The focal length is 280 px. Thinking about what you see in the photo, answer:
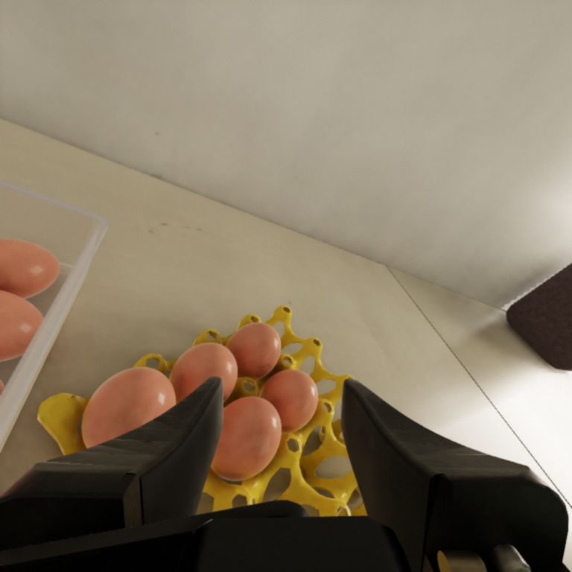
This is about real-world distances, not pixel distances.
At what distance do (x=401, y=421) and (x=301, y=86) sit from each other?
45.0 cm

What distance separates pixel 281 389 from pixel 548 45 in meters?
0.677

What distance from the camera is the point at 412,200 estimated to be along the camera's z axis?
602 mm

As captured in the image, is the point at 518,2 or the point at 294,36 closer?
the point at 294,36

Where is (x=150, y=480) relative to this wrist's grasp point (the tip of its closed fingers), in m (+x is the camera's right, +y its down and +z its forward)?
(-0.024, -0.011, -0.064)

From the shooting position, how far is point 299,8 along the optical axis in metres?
0.334

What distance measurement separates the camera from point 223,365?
0.555 feet

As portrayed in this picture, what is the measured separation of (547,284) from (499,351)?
42.4cm

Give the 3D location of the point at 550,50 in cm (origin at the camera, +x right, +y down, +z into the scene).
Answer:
(43.2, -38.6, 45.0)

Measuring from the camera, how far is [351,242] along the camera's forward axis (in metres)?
0.644

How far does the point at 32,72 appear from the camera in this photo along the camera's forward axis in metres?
0.312

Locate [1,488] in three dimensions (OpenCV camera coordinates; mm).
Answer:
(-142, 101, 138)

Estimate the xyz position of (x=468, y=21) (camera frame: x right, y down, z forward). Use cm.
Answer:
(25.9, -37.5, 39.1)

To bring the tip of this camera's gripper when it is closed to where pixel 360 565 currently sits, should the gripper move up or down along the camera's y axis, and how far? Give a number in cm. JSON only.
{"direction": "up", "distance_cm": 2.5}

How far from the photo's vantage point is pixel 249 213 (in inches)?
20.33

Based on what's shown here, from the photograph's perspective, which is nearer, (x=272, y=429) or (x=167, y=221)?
(x=272, y=429)

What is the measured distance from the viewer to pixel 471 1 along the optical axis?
37.5cm

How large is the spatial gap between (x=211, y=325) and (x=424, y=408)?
31.1 centimetres

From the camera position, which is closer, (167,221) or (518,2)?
(167,221)

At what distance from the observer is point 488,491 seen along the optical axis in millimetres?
47

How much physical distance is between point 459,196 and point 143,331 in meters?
0.697

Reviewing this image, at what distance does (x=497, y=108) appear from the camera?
0.500m

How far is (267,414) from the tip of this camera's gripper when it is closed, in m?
0.052

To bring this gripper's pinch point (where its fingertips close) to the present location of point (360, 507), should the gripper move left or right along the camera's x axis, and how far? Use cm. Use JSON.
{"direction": "right", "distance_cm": 5.6}

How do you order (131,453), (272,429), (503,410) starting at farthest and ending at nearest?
(503,410) > (272,429) > (131,453)

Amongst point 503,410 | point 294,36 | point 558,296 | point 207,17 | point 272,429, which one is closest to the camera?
point 272,429

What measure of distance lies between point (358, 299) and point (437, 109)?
0.352 metres
